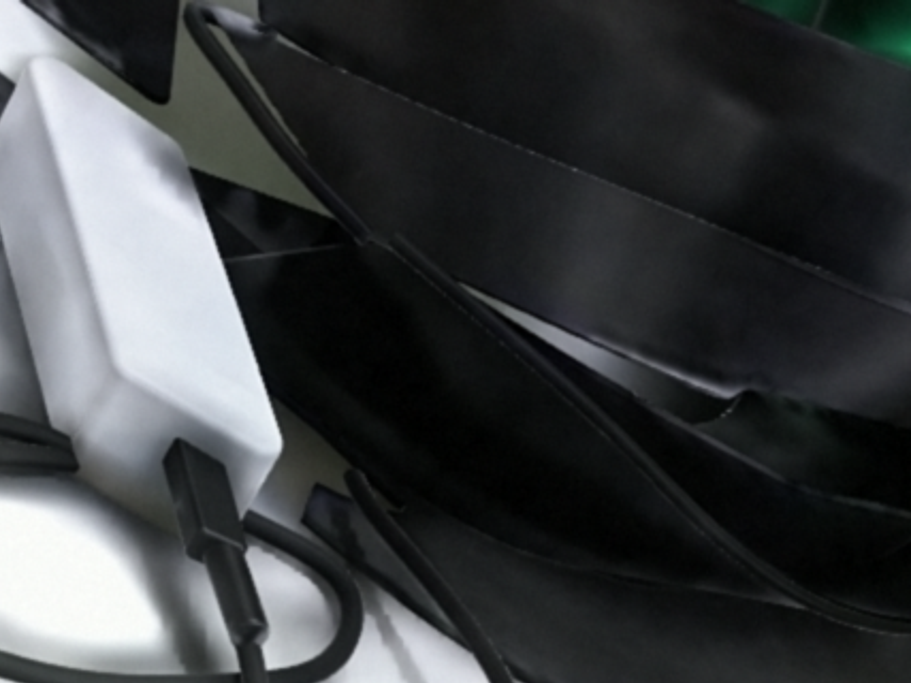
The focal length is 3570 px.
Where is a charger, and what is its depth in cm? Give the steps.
Pixel: (116, 357)
Endpoints: (40, 387), (240, 318)
Apparent span = sqrt((240 - 40)^2 + (387 - 318)^2) = 212 px
Physical span ≈ 3.9 cm
Depth = focal length * physical span / apparent span = 3570 * 3.9 / 212 = 65.7 cm
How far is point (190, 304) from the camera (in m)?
0.65
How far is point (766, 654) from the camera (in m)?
0.69
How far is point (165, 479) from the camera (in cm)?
63.5
